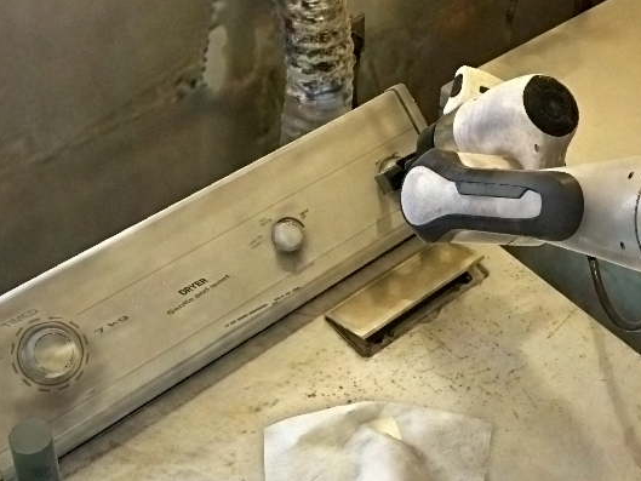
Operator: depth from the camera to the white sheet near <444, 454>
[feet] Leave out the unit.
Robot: 3.8
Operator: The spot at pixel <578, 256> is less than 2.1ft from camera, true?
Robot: no
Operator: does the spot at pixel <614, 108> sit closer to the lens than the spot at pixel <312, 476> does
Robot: no
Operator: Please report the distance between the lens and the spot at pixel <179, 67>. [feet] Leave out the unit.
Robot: 4.9
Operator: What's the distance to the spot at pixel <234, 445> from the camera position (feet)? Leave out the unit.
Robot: 3.9
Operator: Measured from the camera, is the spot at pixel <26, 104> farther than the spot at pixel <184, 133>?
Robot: no
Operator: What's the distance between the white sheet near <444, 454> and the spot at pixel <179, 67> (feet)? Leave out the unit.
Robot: 2.3
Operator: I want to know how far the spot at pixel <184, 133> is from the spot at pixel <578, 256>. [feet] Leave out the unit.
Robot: 2.1
